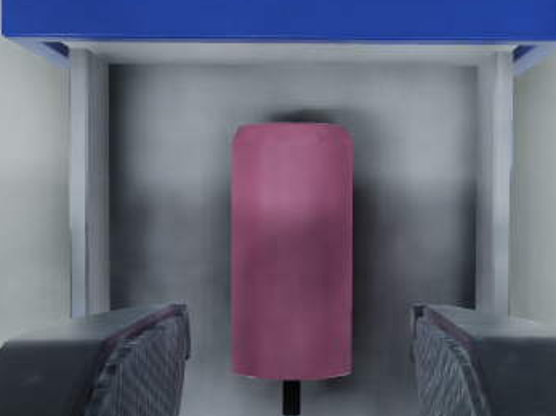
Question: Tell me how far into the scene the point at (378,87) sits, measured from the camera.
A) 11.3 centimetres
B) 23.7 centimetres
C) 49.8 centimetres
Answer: A

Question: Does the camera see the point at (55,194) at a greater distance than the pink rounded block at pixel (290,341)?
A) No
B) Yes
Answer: B

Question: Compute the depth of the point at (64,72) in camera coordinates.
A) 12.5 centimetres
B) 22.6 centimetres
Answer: A

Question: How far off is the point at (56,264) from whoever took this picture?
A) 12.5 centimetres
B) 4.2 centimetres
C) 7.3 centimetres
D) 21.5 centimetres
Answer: A

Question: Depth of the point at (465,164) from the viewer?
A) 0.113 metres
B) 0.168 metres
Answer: A

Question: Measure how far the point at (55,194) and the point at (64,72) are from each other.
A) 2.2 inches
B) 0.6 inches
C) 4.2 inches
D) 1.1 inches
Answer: B

